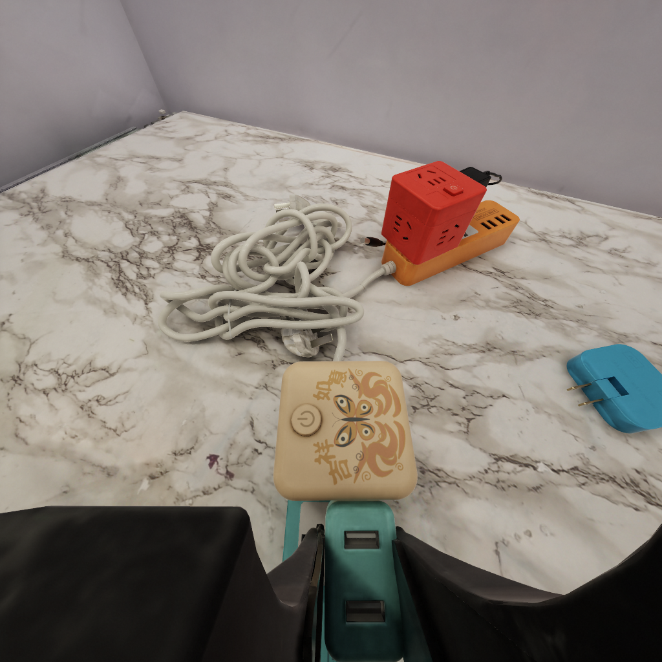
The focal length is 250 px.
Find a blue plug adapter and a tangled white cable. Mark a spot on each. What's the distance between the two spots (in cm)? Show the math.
Blue plug adapter: at (645, 388), depth ≈ 19.5 cm
Tangled white cable: at (295, 336), depth ≈ 20.7 cm
Offset across the image ≈ 27.4 cm
Depth offset = 20.7 − 19.5 = 1.2 cm
Distance = √(offset across the image² + depth offset²) = √(27.4² + 1.2²) = 27.4 cm
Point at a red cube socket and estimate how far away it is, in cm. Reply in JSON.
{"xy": [422, 225], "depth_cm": 21.5}
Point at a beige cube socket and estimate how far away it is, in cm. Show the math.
Pixel: (351, 404)
Edge pixels: (277, 431), (410, 429)
Span in the image = √((410 − 277)² + (431 − 429)²) = 133 px
Actual span ≈ 5.6 cm
Distance = focal length × actual span ÷ span in the image = 250 × 5.6 ÷ 133 = 10.5 cm
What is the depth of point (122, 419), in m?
0.198
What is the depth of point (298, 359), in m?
0.226
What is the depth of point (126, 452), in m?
0.186
